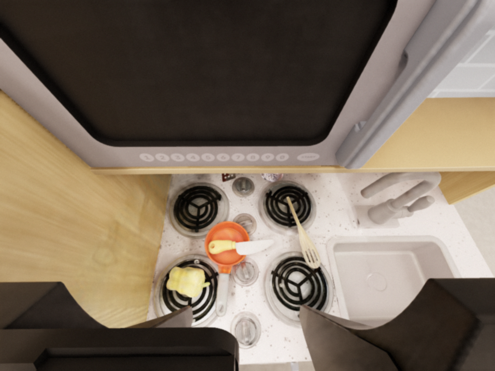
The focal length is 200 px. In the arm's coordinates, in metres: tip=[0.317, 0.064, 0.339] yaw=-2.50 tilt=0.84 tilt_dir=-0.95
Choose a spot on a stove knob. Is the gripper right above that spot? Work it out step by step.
Stove knob: at (247, 331)
Spot straight below the gripper: (242, 302)
Offset right in the image ≈ 0.006 m
Offset up in the image ≈ -0.042 m
Image right, in the arm's axes = (cos(yaw), sin(yaw)) = (cos(-2.50), sin(-2.50)) = (-0.801, -0.598)
Image up, in the arm's axes = (-sin(yaw), cos(yaw)) = (0.598, -0.801)
Move = offset right · image right + offset up · image up = 0.006 · (-0.801, -0.598) + (-0.042) · (0.598, -0.801) = (-0.030, 0.030) m
Goal = tip + move = (0.317, 0.064) + (-0.030, 0.030) = (0.287, 0.094) m
Length of the move = √((-0.030)² + 0.030²) = 0.042 m
Lined up (within 0.02 m)? 0.042 ≥ 0.02, so no
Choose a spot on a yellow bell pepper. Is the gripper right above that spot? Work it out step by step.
Yellow bell pepper: at (193, 277)
Spot straight below the gripper: (242, 302)
Offset right in the image ≈ -0.083 m
Offset up in the image ≈ 0.039 m
Image right, in the arm's axes = (cos(yaw), sin(yaw)) = (cos(-2.50), sin(-2.50)) = (-0.801, -0.598)
Image up, in the arm's axes = (-sin(yaw), cos(yaw)) = (0.598, -0.801)
Move = offset right · image right + offset up · image up = -0.083 · (-0.801, -0.598) + 0.039 · (0.598, -0.801) = (0.090, 0.018) m
Goal = tip + move = (0.317, 0.064) + (0.090, 0.018) = (0.407, 0.082) m
Length of the move = √(0.090² + 0.018²) = 0.092 m
Lined up (within 0.02 m)? 0.092 ≥ 0.02, so no
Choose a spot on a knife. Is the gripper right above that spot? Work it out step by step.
Knife: at (247, 246)
Spot straight below the gripper: (242, 302)
Offset right in the image ≈ 0.008 m
Offset up in the image ≈ 0.095 m
Image right, in the arm's axes = (cos(yaw), sin(yaw)) = (cos(-2.50), sin(-2.50)) = (-0.801, -0.598)
Image up, in the arm's axes = (-sin(yaw), cos(yaw)) = (0.598, -0.801)
Move = offset right · image right + offset up · image up = 0.008 · (-0.801, -0.598) + 0.095 · (0.598, -0.801) = (0.050, -0.081) m
Goal = tip + move = (0.317, 0.064) + (0.050, -0.081) = (0.367, -0.017) m
Length of the move = √(0.050² + (-0.081)²) = 0.095 m
Lined up (within 0.02 m)? 0.095 ≥ 0.02, so no
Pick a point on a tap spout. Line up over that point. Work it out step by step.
Tap spout: at (420, 190)
Spot straight below the gripper: (242, 302)
Offset right in the image ≈ 0.293 m
Offset up in the image ≈ 0.162 m
Image right, in the arm's axes = (cos(yaw), sin(yaw)) = (cos(-2.50), sin(-2.50)) = (-0.801, -0.598)
Image up, in the arm's axes = (-sin(yaw), cos(yaw)) = (0.598, -0.801)
Move = offset right · image right + offset up · image up = 0.293 · (-0.801, -0.598) + 0.162 · (0.598, -0.801) = (-0.138, -0.305) m
Goal = tip + move = (0.317, 0.064) + (-0.138, -0.305) = (0.179, -0.241) m
Length of the move = √((-0.138)² + (-0.305)²) = 0.335 m
Already lined up (within 0.02 m)? 0.335 ≥ 0.02, so no
